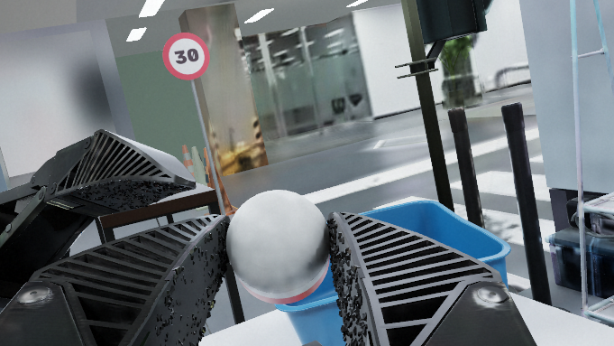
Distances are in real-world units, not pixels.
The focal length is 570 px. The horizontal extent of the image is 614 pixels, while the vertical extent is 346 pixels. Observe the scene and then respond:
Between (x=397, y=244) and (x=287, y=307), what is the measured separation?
48.8cm

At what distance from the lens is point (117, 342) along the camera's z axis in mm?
94

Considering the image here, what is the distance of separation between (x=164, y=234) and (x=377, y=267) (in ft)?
0.166

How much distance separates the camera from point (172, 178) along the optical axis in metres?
0.211

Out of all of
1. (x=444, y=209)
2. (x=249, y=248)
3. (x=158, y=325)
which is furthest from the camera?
(x=444, y=209)

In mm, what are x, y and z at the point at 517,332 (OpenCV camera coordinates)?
(34, 26, 91)

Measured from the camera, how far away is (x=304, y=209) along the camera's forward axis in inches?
5.56

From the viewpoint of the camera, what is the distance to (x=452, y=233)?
0.728 m

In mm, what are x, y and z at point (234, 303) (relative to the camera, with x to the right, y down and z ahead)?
(-219, 394, 1737)

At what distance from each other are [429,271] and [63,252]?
0.220 meters

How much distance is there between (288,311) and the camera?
0.588 m

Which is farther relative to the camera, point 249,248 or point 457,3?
point 457,3

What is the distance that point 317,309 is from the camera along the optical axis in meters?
0.591

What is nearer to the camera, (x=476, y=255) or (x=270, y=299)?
(x=270, y=299)

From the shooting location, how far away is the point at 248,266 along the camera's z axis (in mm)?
138

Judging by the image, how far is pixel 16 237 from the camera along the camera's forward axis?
0.260 meters

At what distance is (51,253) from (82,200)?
0.170 ft

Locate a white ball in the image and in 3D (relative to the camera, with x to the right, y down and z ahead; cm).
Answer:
(276, 238), at (-0.7, 1.6, 13.5)
